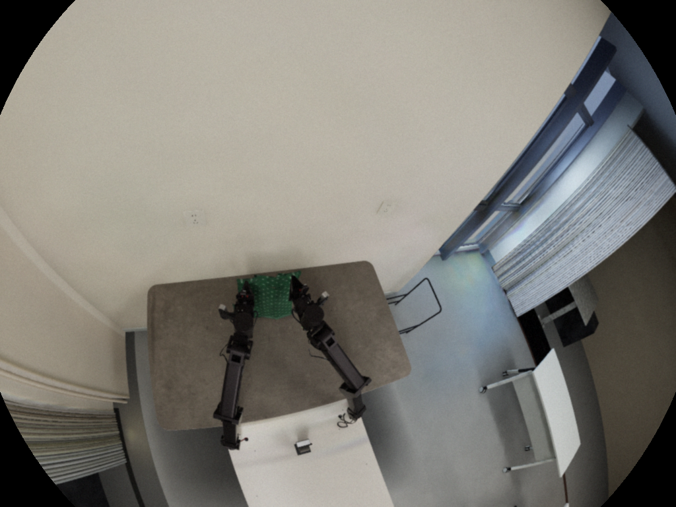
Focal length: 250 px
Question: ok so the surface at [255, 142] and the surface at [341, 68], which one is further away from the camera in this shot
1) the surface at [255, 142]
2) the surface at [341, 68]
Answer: 1

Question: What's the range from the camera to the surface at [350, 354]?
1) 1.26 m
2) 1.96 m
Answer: 1

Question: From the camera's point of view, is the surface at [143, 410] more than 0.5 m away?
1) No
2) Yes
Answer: 2

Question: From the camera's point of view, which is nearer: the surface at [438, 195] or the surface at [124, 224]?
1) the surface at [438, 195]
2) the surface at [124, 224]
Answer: 2

